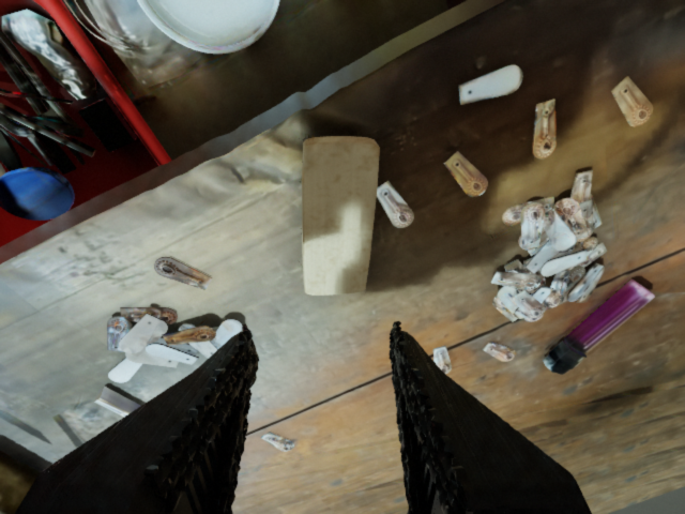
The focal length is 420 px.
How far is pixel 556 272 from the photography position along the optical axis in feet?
0.788

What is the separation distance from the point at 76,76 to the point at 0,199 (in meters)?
0.128

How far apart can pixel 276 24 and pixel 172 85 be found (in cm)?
9.2

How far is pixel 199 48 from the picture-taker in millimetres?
277

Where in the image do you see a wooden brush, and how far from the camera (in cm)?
(345, 223), 18.1 cm

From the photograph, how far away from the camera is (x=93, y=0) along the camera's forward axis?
276 mm

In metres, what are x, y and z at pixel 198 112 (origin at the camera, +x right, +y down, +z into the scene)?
(-0.116, -0.116, 0.339)

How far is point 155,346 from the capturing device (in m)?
0.225

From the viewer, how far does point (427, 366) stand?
0.371 ft

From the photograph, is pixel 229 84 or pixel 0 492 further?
pixel 229 84

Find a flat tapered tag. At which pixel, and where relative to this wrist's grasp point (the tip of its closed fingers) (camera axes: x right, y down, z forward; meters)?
[472,93], offset (0.062, -0.100, 0.034)

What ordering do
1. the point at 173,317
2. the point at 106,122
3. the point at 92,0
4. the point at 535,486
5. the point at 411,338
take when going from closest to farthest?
the point at 535,486 < the point at 411,338 < the point at 173,317 < the point at 92,0 < the point at 106,122

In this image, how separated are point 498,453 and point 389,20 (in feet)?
1.074

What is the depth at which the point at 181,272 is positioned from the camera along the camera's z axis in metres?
0.210

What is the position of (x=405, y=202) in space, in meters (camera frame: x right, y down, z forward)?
(0.031, -0.027, 0.207)

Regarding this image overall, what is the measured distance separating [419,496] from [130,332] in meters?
0.169

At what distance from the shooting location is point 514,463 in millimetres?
76

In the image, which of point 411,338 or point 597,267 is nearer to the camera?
point 411,338

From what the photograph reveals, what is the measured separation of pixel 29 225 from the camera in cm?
36.7
